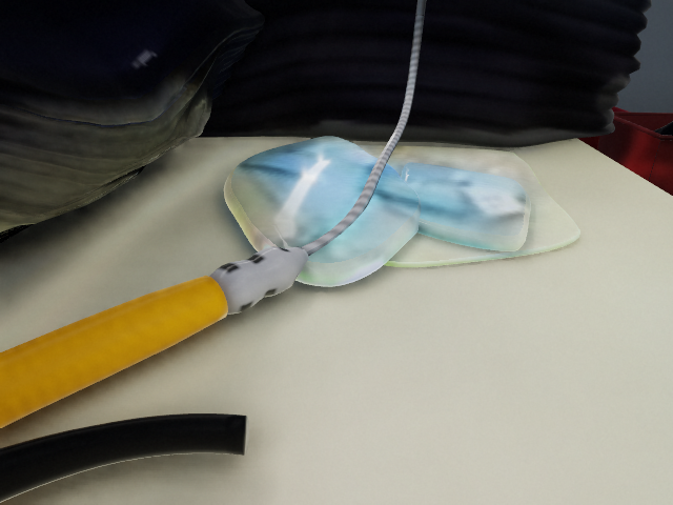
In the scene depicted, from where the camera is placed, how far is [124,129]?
0.976 ft

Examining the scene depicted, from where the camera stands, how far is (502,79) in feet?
1.569

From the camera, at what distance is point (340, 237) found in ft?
0.780

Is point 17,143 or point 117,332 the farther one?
point 17,143

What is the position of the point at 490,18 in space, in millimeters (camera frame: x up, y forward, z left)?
(243, 473, -160)

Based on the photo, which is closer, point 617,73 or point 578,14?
point 578,14

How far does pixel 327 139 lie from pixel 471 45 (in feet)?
0.607

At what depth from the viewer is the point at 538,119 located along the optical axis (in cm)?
48.3

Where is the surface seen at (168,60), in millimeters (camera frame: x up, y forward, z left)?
(151, 358, 132)

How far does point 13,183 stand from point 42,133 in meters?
0.033

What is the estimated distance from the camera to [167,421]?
0.122 meters

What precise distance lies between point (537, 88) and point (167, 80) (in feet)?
1.229

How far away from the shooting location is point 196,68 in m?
0.378

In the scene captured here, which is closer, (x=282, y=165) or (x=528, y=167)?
(x=282, y=165)

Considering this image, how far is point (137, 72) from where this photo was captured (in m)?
0.339

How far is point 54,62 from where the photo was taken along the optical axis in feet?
0.884

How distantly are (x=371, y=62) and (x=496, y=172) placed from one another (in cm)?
19.4
